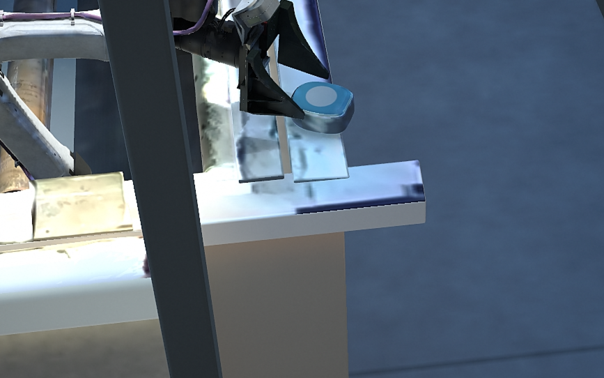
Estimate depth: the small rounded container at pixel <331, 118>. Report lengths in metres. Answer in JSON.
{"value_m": 1.78}
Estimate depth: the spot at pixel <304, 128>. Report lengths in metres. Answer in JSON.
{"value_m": 1.80}
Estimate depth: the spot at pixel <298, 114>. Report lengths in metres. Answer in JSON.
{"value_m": 1.76}
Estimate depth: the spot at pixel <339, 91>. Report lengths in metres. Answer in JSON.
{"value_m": 1.80}
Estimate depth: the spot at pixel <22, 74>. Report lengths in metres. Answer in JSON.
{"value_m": 2.36}
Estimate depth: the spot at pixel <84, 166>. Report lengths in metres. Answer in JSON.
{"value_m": 1.98}
